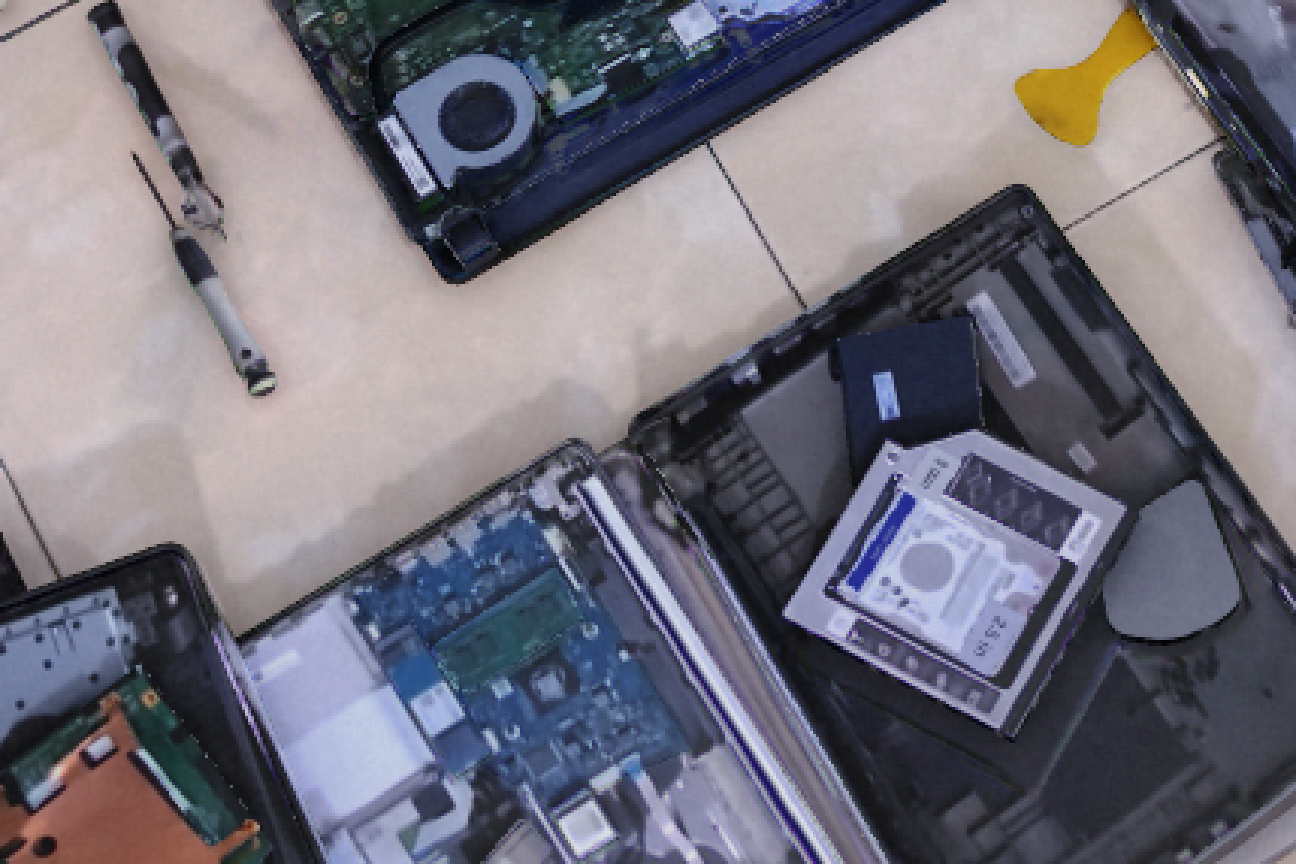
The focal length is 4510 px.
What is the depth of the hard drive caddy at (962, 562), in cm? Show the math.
Physical size: about 13.1 cm
Edges: (896, 682), (1025, 450)
Apparent size = sqrt((1025 - 896)^2 + (682 - 450)^2) = 265 px
Distance from the camera = focal length * physical size / apparent size = 4510 * 13.1 / 265 = 222.9 cm
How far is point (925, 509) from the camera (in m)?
2.235
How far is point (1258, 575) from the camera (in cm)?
222.8
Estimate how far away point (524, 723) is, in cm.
222.1
